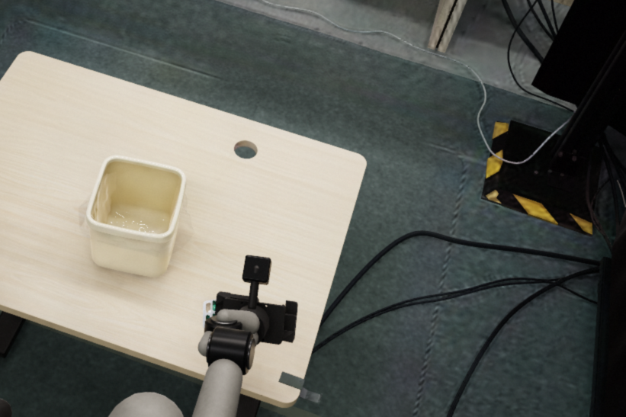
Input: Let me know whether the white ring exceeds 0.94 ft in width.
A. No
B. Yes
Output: A. No
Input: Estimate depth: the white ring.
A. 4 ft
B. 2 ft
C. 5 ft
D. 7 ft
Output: C. 5 ft
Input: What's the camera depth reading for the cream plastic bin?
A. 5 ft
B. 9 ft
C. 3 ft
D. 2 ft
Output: A. 5 ft
